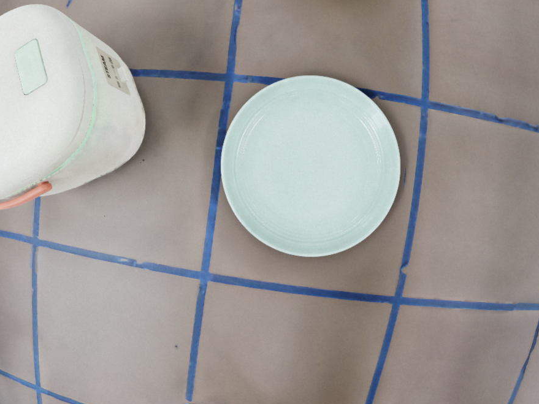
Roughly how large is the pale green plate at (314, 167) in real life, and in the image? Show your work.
Actual size ≈ 20.0 cm
Edge pixels: (310, 75), (310, 256)
Size in the image = 256 − 75 = 181 px
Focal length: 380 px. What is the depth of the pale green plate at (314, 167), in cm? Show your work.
Distance = focal length × actual size / size in the image = 380 × 20.0 / 181 = 42.0 cm
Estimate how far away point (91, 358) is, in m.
0.478
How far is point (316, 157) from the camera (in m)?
0.418
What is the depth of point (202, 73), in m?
0.443
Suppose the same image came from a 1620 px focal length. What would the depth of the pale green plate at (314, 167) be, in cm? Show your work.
Distance = focal length × actual size / size in the image = 1620 × 20.0 / 181 = 179.0 cm
